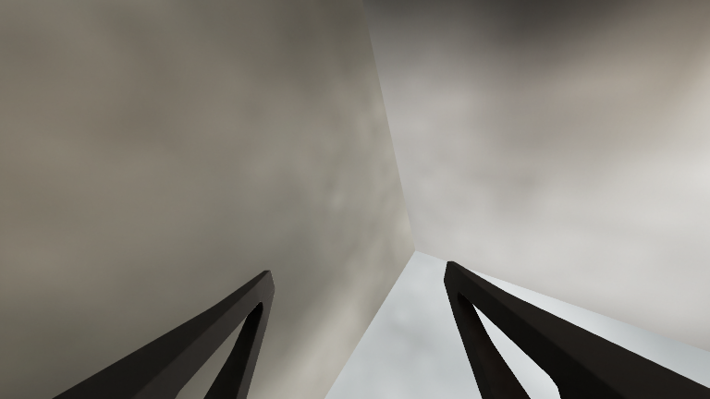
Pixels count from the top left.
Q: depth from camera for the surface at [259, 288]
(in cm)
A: 9.8 cm.
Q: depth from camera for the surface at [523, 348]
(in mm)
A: 63 mm.
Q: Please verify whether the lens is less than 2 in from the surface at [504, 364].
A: No.
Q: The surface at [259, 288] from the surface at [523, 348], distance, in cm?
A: 9.7 cm.
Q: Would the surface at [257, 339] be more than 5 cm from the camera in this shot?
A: Yes.
